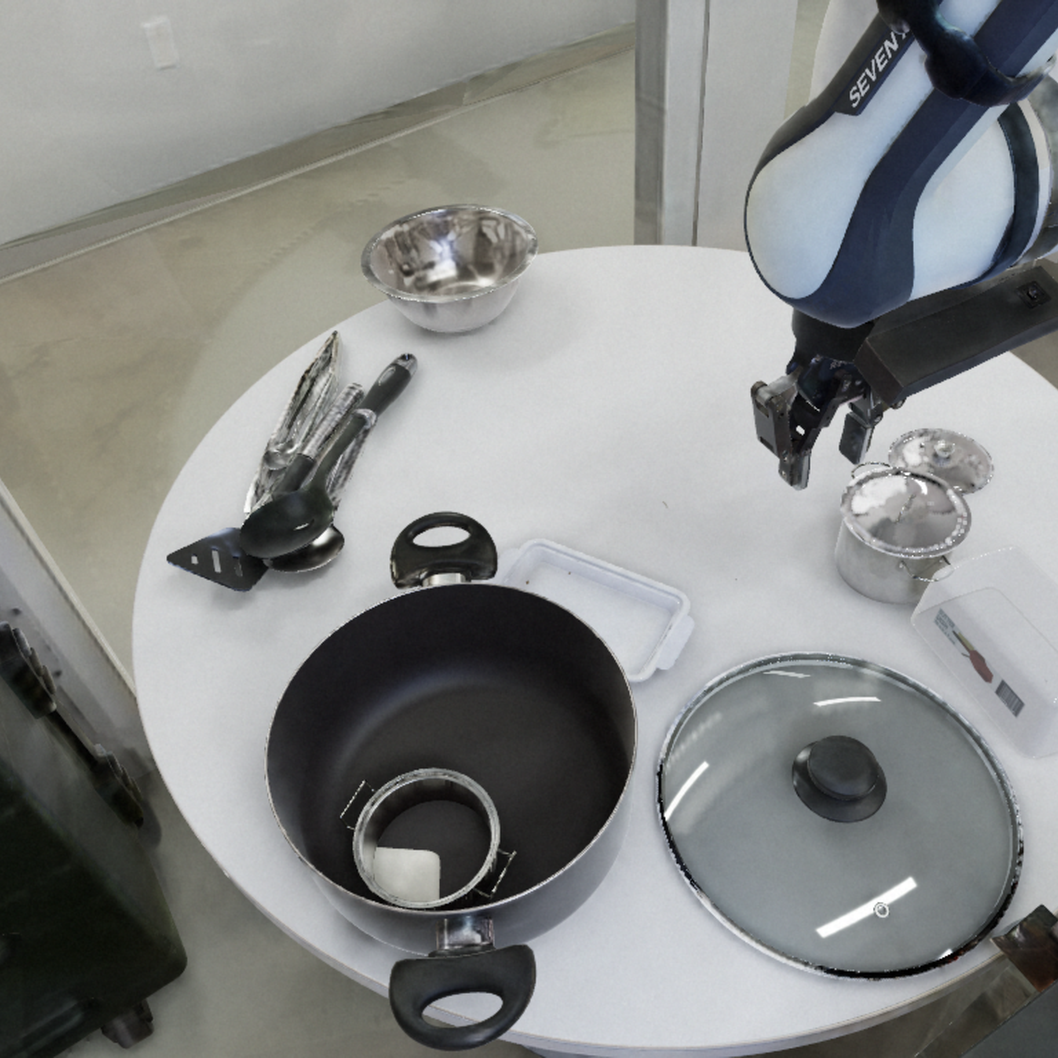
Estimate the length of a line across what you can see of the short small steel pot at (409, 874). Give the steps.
True size ≈ 10.0 cm
Edges: (355, 865), (498, 816)
Apparent size = √((498 - 355)² + (865 - 816)²) = 151 px
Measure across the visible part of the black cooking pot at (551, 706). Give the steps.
True size ≈ 25.2 cm
Edges: (349, 920), (580, 618)
Apparent size = √((580 - 349)² + (920 - 618)²) = 380 px
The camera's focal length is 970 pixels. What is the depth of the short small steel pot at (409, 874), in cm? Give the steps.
Distance = focal length · true size / apparent size = 970 · 10.0 / 151 = 64.2 cm
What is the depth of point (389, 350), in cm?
110.4
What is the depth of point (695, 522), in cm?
88.8
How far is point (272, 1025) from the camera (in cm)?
130.9
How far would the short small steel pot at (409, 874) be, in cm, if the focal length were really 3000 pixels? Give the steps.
Distance = focal length · true size / apparent size = 3000 · 10.0 / 151 = 198.7 cm
